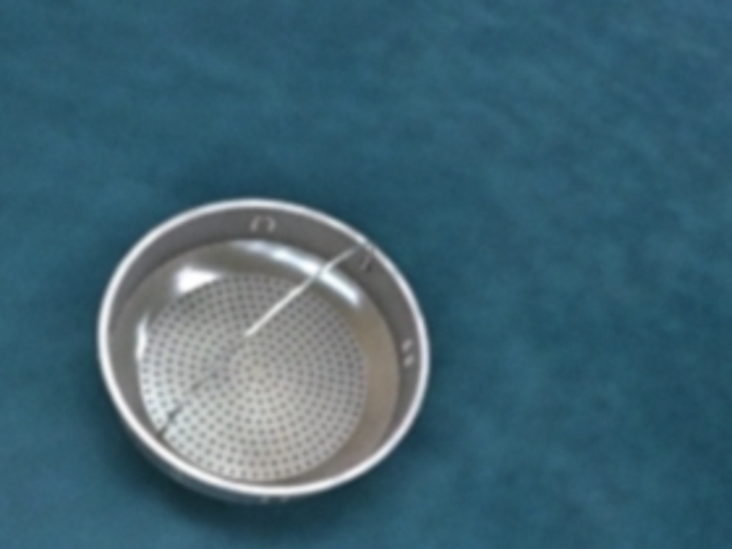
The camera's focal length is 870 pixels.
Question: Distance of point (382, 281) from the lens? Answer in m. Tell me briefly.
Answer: Looks like 0.154 m.

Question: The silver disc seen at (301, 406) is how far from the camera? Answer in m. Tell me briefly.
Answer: 0.150 m.

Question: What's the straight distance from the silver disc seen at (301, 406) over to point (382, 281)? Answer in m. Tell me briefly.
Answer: Around 0.026 m, point to point.

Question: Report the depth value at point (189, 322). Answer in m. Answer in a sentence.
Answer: I'd say 0.152 m.

